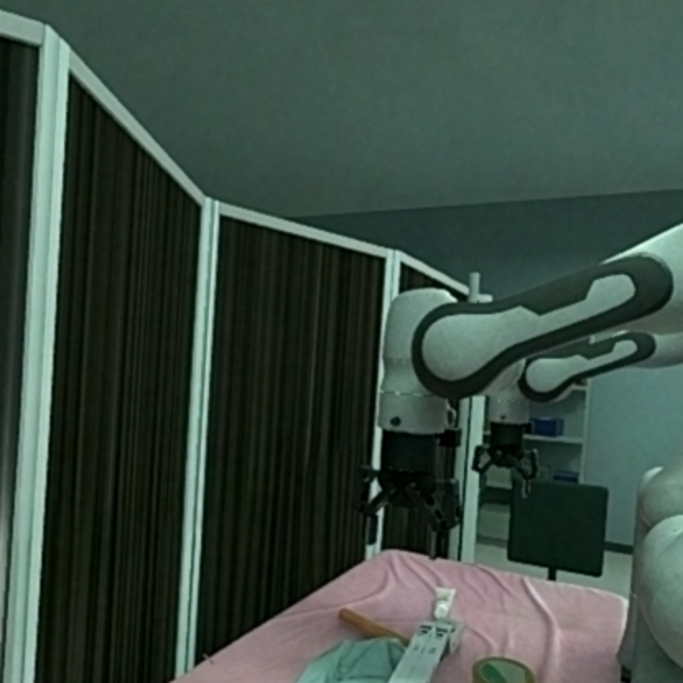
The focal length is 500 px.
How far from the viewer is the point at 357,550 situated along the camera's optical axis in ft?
5.63

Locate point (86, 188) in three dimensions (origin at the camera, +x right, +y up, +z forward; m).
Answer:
(-0.418, 0.248, 0.984)

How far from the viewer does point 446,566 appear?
1365 mm

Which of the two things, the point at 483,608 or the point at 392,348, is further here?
the point at 483,608

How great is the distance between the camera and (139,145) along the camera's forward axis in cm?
116.7

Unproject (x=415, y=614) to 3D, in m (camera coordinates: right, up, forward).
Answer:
(0.183, -0.640, 1.060)

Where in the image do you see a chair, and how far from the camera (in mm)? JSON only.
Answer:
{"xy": [575, 519], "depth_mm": 1762}

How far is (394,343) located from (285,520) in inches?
46.40

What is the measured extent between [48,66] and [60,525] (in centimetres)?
72.4

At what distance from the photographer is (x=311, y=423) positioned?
1662mm

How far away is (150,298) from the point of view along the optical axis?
4.026 ft

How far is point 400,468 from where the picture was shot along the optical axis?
59.0 centimetres

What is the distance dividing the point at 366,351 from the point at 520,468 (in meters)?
0.86

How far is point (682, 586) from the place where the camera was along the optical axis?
351 millimetres

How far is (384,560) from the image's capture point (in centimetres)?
141.8

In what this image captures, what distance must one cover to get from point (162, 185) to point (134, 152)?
0.436 feet

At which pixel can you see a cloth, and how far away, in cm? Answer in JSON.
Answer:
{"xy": [356, 678], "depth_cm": 77.8}
